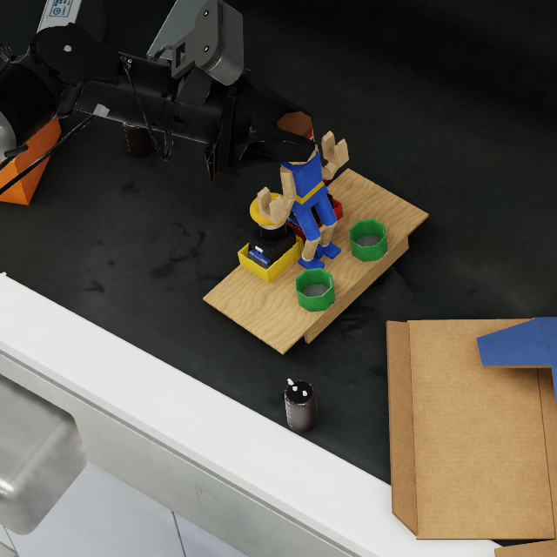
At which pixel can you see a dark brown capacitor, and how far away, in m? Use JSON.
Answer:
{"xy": [298, 392], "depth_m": 1.232}

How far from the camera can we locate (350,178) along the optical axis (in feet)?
4.62

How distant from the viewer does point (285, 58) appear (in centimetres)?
156.5

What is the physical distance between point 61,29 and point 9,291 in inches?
13.79

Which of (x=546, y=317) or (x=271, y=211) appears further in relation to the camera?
(x=546, y=317)

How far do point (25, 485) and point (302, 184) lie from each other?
62.5 cm

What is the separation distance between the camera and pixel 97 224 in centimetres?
143.4

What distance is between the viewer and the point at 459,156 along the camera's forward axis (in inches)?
57.37

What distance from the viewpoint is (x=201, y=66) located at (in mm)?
1105

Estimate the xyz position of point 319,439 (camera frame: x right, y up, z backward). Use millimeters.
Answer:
(38, -149, -1259)

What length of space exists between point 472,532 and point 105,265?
1.541 feet

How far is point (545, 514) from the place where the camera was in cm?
119.1

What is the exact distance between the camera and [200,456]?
126.2cm

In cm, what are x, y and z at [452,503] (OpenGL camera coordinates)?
(15.3, -19.9, -120.3)

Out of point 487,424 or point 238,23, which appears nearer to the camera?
point 238,23

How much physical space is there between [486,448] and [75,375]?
40.0 cm

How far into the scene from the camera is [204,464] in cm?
127.0

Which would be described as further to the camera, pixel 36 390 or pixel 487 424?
pixel 36 390
